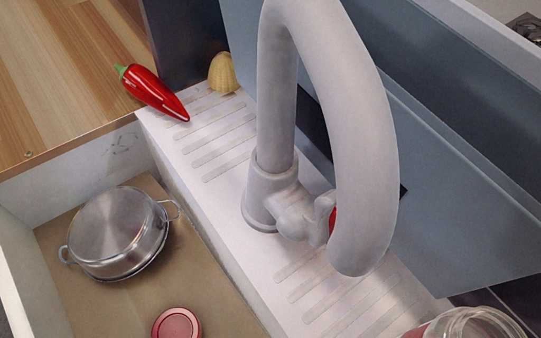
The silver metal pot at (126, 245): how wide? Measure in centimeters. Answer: Approximately 9.5 centimeters.
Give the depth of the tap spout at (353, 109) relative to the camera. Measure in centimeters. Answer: Depth: 9.1 centimeters.
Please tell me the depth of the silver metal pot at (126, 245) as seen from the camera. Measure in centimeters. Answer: That's 33.9 centimeters.
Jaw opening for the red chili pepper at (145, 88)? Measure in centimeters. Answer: Looks like 2.8 centimeters.
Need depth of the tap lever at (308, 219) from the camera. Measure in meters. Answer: The camera is 0.242 meters from the tap lever at (308, 219).
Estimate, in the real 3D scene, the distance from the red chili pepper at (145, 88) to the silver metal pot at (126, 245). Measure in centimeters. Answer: I get 14.9 centimeters.
